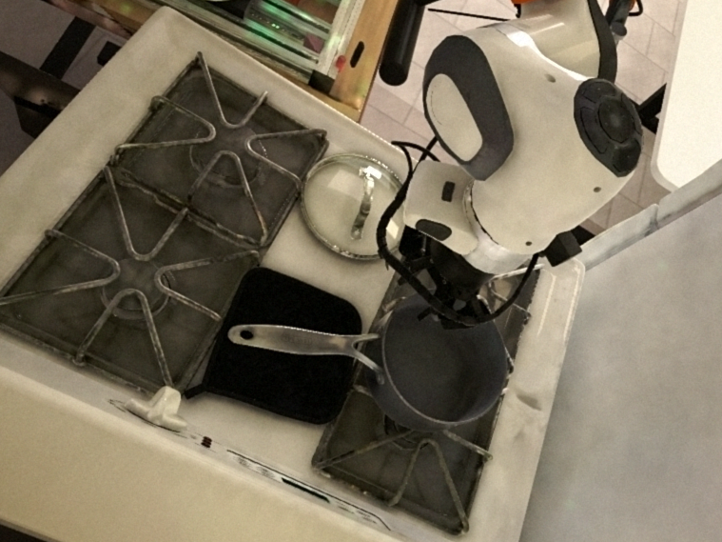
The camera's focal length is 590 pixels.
Looking through the camera, the oven knob at (x=159, y=411) is about 46 cm away.
The camera is separated from the dark grey pot at (x=398, y=368) by 76 cm.
The depth of the point at (x=396, y=137) is 212 cm.
The grate at (x=154, y=101) is farther from the camera than the point at (x=712, y=339) by 16 cm.
The estimated distance from the point at (x=712, y=339) to the grate at (x=154, y=101) is 75 cm.
The z-distance from the camera to the point at (x=233, y=355) is 73 cm.
Along the optical axis, the point at (x=14, y=245) is offset behind the point at (x=456, y=154) by 24 cm.
